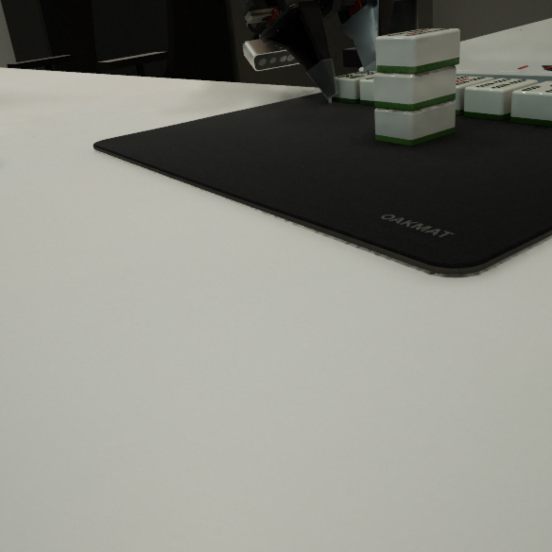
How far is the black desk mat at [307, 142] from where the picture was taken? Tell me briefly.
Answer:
It's about 41.9 centimeters away.
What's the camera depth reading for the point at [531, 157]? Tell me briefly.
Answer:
About 33.5 centimeters.
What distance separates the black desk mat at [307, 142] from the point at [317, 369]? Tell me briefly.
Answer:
~26.9 centimeters
